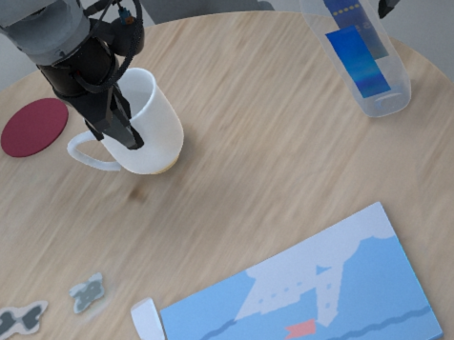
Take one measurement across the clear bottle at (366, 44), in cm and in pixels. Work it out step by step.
Real size ≈ 6.7 cm
Edge pixels: (333, 65), (386, 33)
Apparent size = √((386 − 333)² + (65 − 33)²) = 62 px
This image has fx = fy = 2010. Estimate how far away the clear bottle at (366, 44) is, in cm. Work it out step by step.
Depth = focal length × real size / apparent size = 2010 × 6.7 / 62 = 217.2 cm
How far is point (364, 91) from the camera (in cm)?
213.1
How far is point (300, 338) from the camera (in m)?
2.005
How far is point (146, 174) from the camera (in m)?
2.291
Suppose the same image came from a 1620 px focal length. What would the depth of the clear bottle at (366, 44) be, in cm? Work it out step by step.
Depth = focal length × real size / apparent size = 1620 × 6.7 / 62 = 175.1 cm
